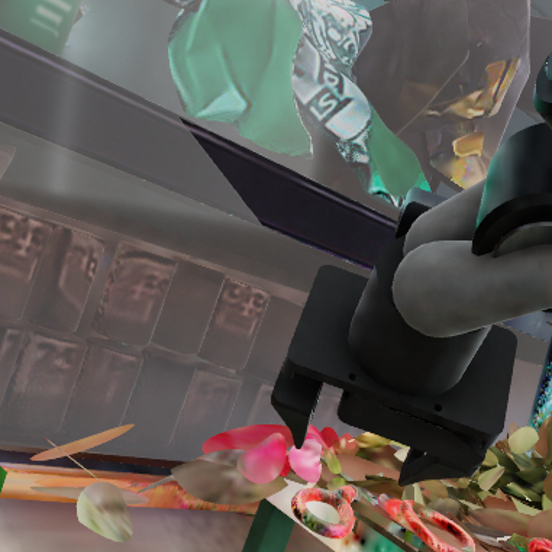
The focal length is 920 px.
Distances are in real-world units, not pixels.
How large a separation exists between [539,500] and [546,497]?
0.019 m

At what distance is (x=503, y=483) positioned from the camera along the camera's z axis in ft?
2.310

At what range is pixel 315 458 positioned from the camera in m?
0.612

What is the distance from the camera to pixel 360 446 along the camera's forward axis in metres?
0.768

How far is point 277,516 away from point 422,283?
1.263ft

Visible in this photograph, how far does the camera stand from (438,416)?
1.305ft

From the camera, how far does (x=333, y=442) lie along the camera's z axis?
2.410 ft

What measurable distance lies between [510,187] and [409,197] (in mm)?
146

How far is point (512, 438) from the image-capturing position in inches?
26.52

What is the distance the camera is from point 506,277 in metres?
0.326

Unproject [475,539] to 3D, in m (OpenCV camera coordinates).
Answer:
(0.133, 0.175, 0.596)

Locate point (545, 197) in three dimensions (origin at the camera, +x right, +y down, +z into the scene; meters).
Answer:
(0.093, -0.027, 0.315)

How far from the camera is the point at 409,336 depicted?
0.376 meters

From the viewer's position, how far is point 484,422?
400 mm

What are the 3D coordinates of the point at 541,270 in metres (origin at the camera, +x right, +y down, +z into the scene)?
(0.092, -0.002, 0.316)
